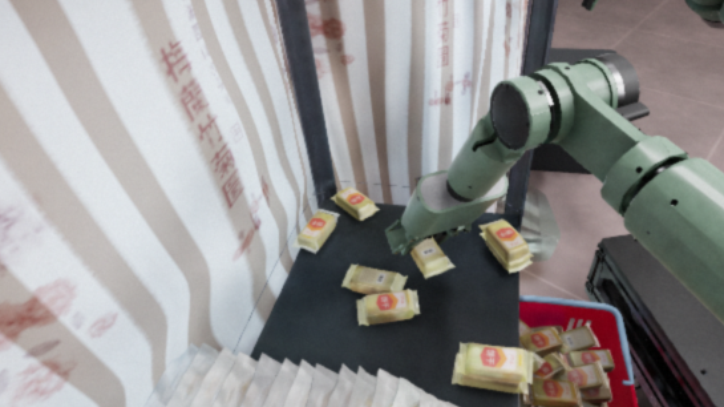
how far away is the yellow snack packet at pixel (x=423, y=254) from the camera in this shot
(Unit: centimetres)
64.2 centimeters
how far away is the red basket at pixel (x=555, y=307) from the camera in this shot
(Unit: centimetres)
79.8 centimeters
how far away is pixel (x=658, y=213) from the camera in this shot
(Unit: centimetres)
27.0 centimeters
how far away is pixel (x=615, y=220) from the camera in this shot
(Unit: centimetres)
136.4 centimeters
how far away is pixel (x=607, y=160) from the camera in this shot
(Unit: centimetres)
32.6 centimeters
how far away is pixel (x=715, y=394) from the camera in this shot
(Unit: centimetres)
58.9 centimeters
Depth estimate for pixel (x=486, y=403), please. (Unit: centimetres)
56.0 centimeters
which is deeper pixel (x=365, y=362) or pixel (x=545, y=120)
pixel (x=365, y=362)
